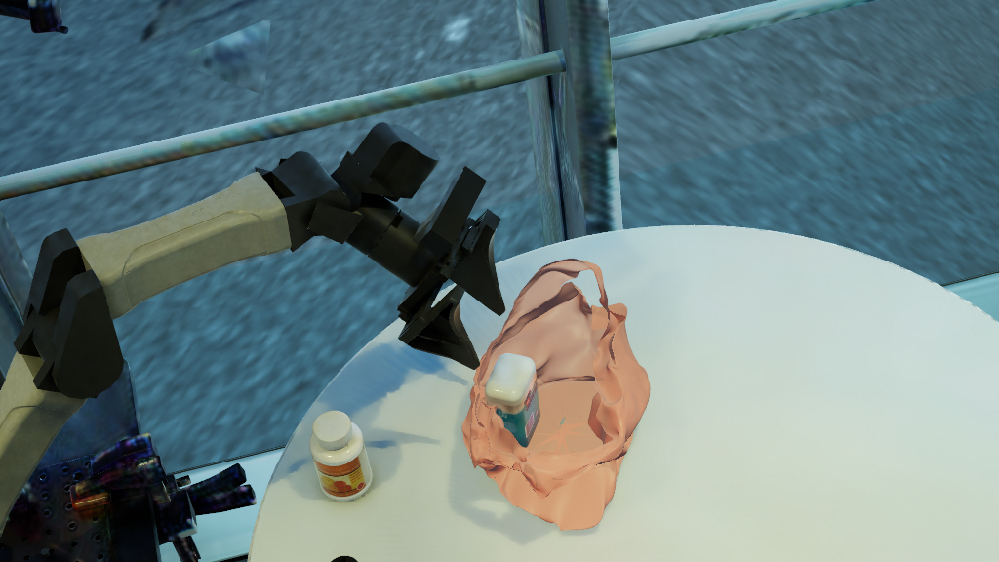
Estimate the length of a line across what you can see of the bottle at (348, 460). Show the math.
Real size: about 5.5 cm
Edge pixels: (316, 471), (367, 455)
Size in the image = sqrt((367 - 316)^2 + (471 - 455)^2) = 53 px
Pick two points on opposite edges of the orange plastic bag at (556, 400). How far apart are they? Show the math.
Real size: about 25.7 cm
Edge pixels: (517, 507), (602, 277)
Size in the image = sqrt((602 - 517)^2 + (507 - 277)^2) = 245 px
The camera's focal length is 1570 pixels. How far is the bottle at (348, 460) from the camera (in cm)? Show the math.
Depth = focal length * real size / size in the image = 1570 * 5.5 / 53 = 162.9 cm
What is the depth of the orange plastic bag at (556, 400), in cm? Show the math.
Depth = focal length * real size / size in the image = 1570 * 25.7 / 245 = 164.7 cm
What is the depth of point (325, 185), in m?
1.444
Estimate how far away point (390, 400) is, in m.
1.746
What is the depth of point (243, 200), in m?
1.430
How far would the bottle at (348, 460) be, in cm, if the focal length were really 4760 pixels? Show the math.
Depth = focal length * real size / size in the image = 4760 * 5.5 / 53 = 494.0 cm
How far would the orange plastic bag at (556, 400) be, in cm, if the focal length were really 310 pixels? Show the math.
Depth = focal length * real size / size in the image = 310 * 25.7 / 245 = 32.5 cm
